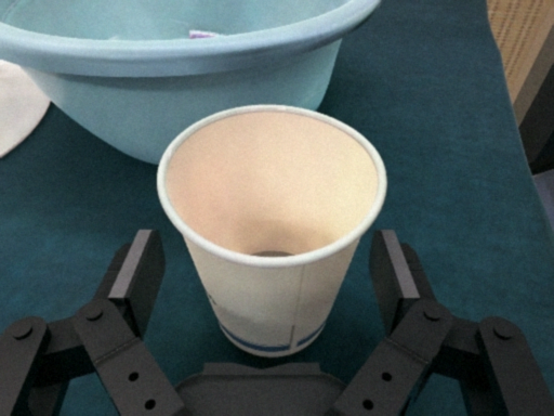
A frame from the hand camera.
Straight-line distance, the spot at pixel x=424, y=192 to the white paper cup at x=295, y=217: 101 millimeters.
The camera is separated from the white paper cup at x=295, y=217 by 186 millimeters.
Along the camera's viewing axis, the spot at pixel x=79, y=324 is 115 millimeters out.
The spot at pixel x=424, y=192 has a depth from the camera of 244 millimeters.
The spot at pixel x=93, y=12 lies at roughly 326 millimeters from the camera.
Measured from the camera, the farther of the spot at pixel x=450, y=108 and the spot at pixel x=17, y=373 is the spot at pixel x=450, y=108.
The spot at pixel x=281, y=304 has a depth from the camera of 128 millimeters.
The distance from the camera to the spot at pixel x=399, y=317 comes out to 128 millimeters.
